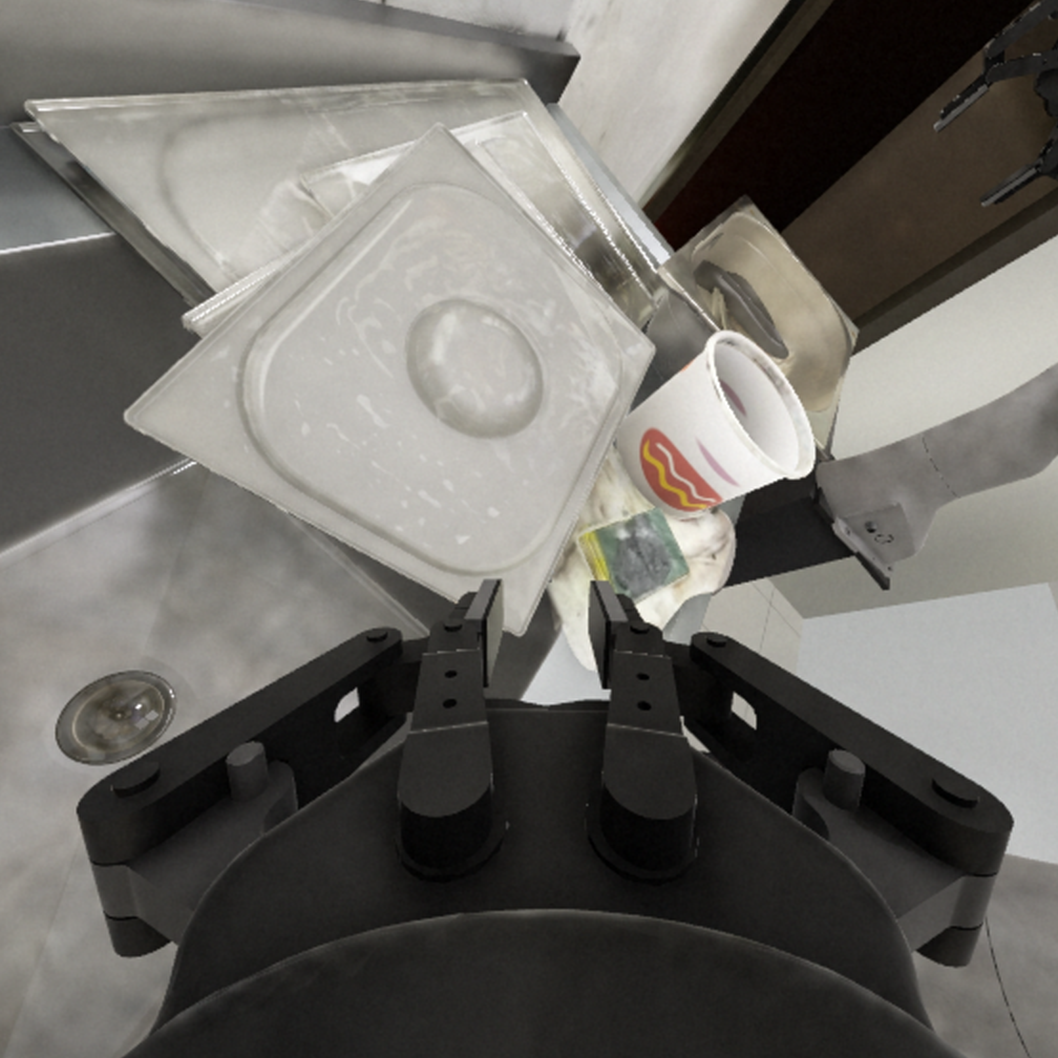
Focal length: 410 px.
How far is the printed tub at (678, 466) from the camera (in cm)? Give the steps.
True size ≈ 13.0 cm
Edge pixels: (665, 384), (761, 485)
Apparent size = √((761 − 665)² + (485 − 384)²) = 139 px
Distance from the camera = focal length × true size ÷ apparent size = 410 × 13.0 ÷ 139 = 38.3 cm
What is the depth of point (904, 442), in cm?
61.3
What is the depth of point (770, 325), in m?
0.650
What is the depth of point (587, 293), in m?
0.386
